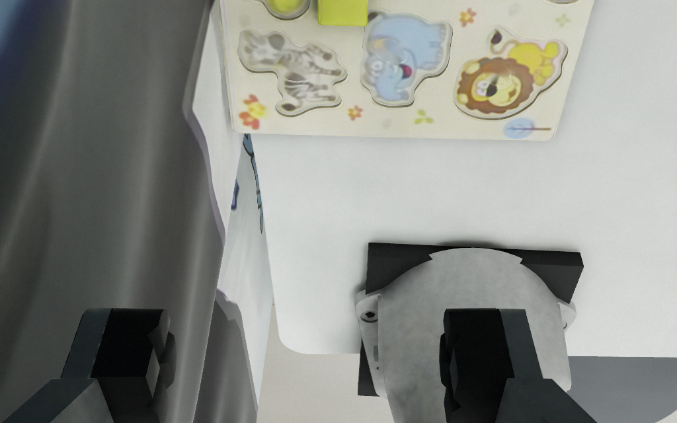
how much deeper in the frame is pixel 607,421 than pixel 513,107
A rough figure will do. Tell me briefly.
Answer: Something like 80 centimetres.
Between pixel 428,387 and pixel 553,276, how far is it? A rough figure will do. Tell me briefly.
Answer: Roughly 15 centimetres.
What depth would a depth sensor at the camera report for pixel 553,276? A rough figure will do. Answer in a sentence.
Answer: Its depth is about 57 centimetres.
What's the distance from my viewpoint to pixel 321,279? A rough figure will do. Tell me briefly.
Answer: Roughly 61 centimetres from the viewpoint.
how far away is pixel 106,407 from the camera in this shot
A rough figure will do. Answer in a sentence.
Answer: It's about 12 centimetres away.
Report the depth value at pixel 352,332. A rough figure will do. Tell me briefly.
Answer: About 66 centimetres.
